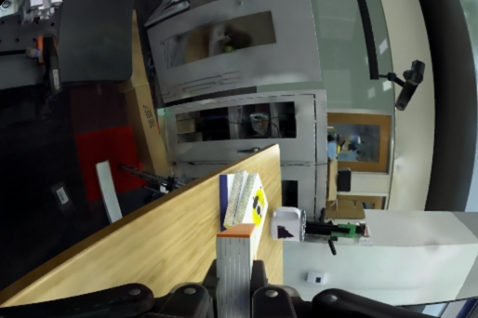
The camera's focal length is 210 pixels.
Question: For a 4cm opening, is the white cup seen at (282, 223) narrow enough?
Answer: No

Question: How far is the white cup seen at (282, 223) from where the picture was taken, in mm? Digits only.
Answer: 549

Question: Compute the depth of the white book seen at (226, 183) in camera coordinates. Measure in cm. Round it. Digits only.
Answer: 30

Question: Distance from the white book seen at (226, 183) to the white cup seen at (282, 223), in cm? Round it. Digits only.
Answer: 30

